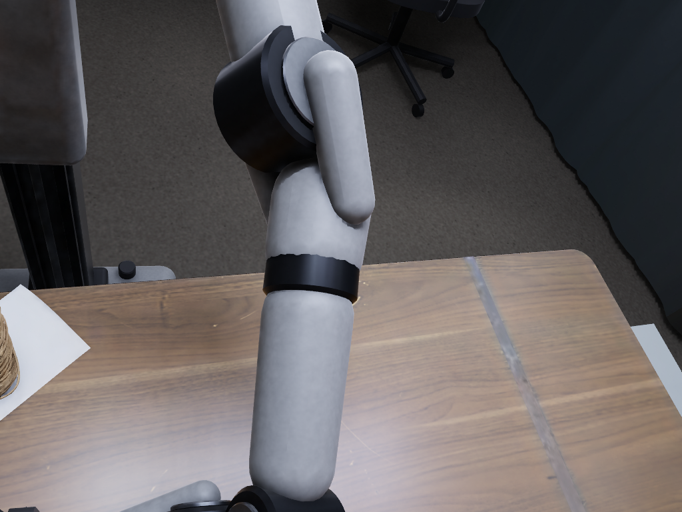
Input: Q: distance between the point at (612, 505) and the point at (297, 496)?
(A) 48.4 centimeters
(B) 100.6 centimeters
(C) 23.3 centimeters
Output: A
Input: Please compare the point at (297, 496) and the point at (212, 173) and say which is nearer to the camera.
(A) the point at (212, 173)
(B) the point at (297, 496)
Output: B
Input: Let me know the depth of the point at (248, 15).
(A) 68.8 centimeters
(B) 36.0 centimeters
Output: B
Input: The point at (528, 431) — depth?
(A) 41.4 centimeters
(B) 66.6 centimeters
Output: B
